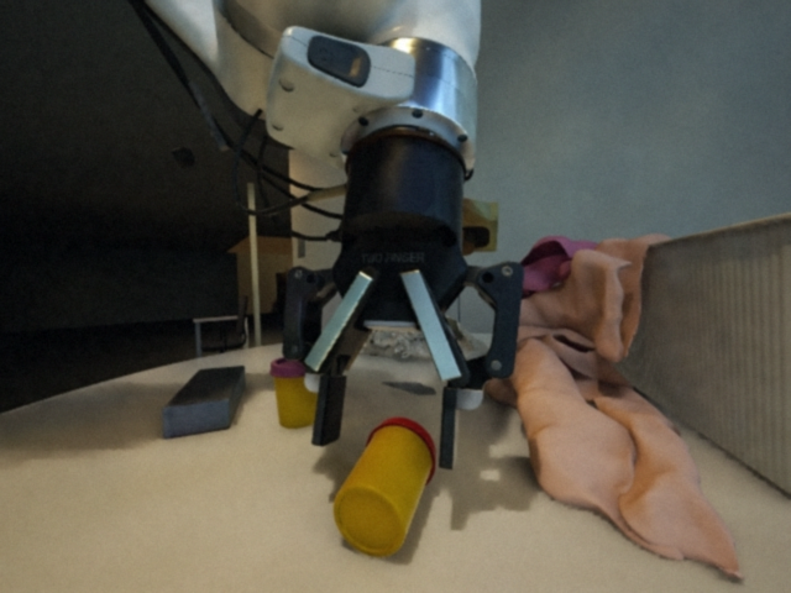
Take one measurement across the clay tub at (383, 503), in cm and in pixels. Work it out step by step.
Actual size ≈ 3.6 cm
Edge pixels: (351, 470), (418, 500)
Size in pixels = √((418 - 351)² + (500 - 470)²) = 73 px
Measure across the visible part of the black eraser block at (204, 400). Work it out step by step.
Actual size ≈ 7.9 cm
Edge pixels: (162, 407), (242, 395)
Size in pixels = √((242 - 162)² + (407 - 395)²) = 81 px
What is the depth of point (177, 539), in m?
0.154
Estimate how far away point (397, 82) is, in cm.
15.9
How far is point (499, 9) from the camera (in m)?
1.007
